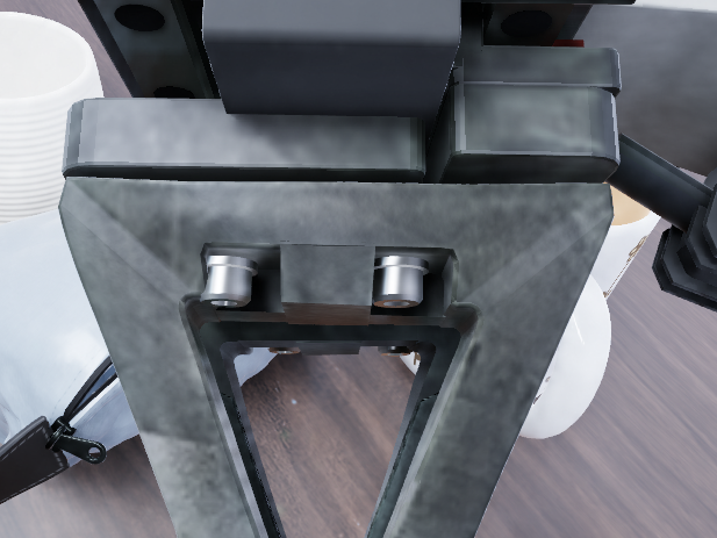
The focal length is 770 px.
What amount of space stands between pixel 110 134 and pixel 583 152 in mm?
55

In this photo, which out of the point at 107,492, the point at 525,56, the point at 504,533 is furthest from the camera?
the point at 504,533

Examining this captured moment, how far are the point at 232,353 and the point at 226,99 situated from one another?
6.5 centimetres

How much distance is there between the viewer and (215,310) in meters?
0.10

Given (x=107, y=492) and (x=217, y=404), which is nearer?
(x=217, y=404)

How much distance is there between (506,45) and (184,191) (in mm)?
41

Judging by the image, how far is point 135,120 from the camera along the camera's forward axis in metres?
0.09

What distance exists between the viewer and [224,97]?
0.288 ft

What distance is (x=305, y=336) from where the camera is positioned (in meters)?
0.13

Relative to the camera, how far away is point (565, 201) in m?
0.09

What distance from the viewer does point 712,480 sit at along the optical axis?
356 millimetres

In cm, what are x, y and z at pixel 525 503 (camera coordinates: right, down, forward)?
(7.0, 9.8, 32.4)

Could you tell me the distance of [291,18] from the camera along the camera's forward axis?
0.08 metres

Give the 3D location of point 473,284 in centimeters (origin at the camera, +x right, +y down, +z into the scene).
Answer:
(1.4, 0.2, 9.2)

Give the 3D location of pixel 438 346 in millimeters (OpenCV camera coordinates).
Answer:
(14, 13, 130)

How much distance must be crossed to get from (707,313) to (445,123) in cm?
39.9

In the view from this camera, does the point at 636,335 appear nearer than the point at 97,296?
No

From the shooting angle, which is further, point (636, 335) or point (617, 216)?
point (636, 335)

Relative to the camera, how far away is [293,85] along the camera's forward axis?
0.09 meters

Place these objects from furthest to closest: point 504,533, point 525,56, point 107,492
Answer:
point 504,533
point 107,492
point 525,56

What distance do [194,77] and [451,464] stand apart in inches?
2.36

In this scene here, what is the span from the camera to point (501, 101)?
0.290 feet

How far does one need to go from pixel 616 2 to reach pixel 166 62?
0.176 feet
